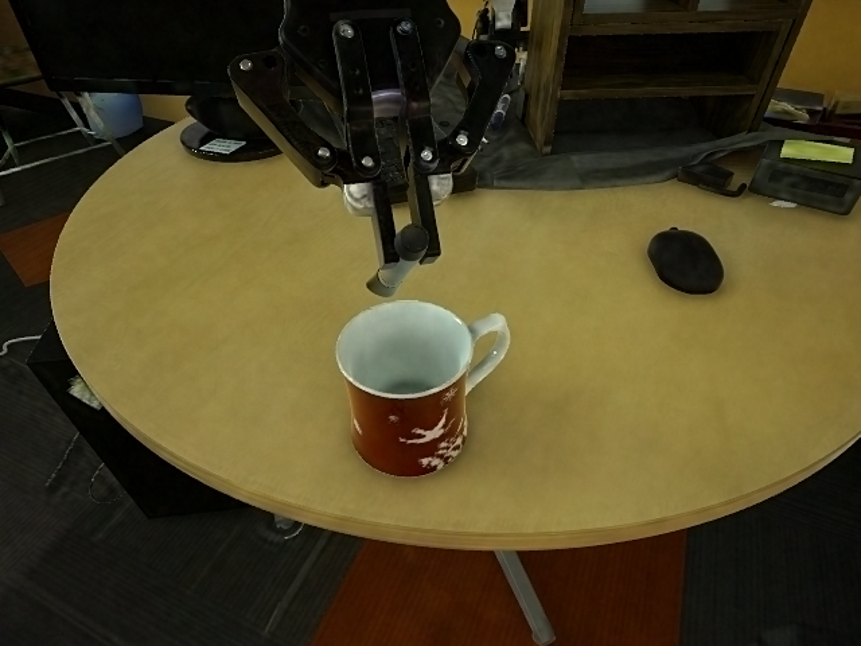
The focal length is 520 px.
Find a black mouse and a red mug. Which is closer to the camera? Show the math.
Black mouse: pixel (669, 256), depth ≈ 54.0 cm
Red mug: pixel (428, 366), depth ≈ 41.5 cm
Compare the depths: 41.5 < 54.0
Closer: red mug
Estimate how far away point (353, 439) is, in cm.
39.5
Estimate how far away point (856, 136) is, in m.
1.26
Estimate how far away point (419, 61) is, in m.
0.23
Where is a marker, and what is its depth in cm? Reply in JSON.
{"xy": [415, 246], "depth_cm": 21.9}
